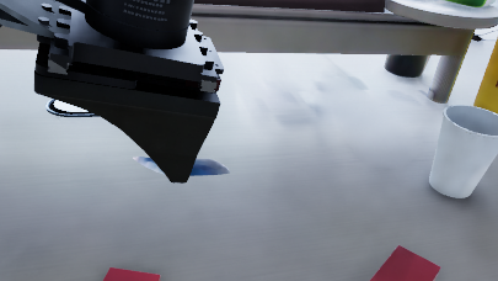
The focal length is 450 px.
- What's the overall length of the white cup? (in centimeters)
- ~10.6 cm
